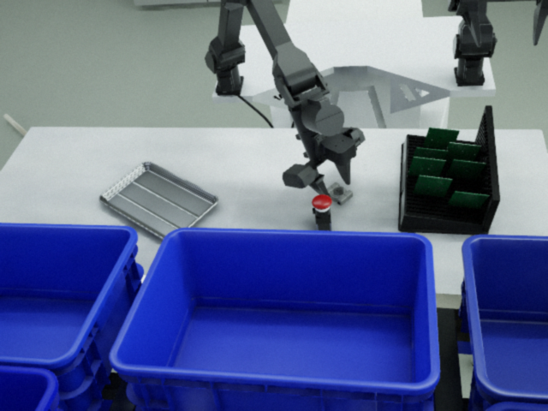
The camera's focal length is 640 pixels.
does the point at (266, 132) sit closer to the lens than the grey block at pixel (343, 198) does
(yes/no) no
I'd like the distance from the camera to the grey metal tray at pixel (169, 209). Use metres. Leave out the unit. 1.34
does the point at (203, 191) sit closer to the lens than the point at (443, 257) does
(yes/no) no
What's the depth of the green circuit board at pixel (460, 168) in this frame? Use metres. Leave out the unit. 1.24
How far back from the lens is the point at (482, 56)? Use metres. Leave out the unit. 1.46
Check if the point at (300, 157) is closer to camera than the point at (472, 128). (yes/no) yes
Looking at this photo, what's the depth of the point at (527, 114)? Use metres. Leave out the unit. 2.77
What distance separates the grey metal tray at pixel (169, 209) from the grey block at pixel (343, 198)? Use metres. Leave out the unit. 0.36
